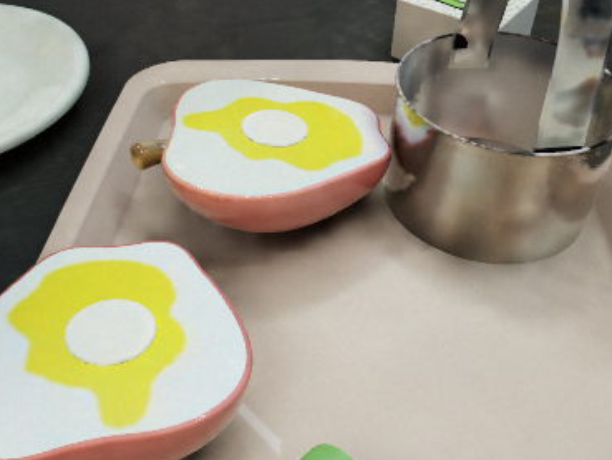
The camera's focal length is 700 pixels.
Query: The surface at <319, 434> — depth?
Options: 233 millimetres | 388 millimetres | 140 millimetres
Result: 140 millimetres
Query: Along the viewing direction, how far away is the surface at <257, 22>?
Options: 273 millimetres | 127 millimetres | 59 millimetres | 27 millimetres
Result: 273 millimetres
Query: Camera-to-surface at <77, 346> range?
Options: 181 millimetres | 125 millimetres | 86 millimetres
Result: 125 millimetres
Query: camera to the surface at <72, 354> distance pls
Options: 192 millimetres | 124 millimetres
Result: 124 millimetres
Query: Does the camera see the surface at <382, 82> from a shorter distance than the surface at <126, 382>?
Options: Yes | No
Result: No
Query: How much distance separates the camera from the surface at <569, 432>?
Options: 90 millimetres | 142 millimetres
Result: 142 millimetres
Query: Length of the straight line joining the surface at <126, 382> and the surface at <257, 22>?
Options: 186 millimetres | 317 millimetres
Result: 186 millimetres
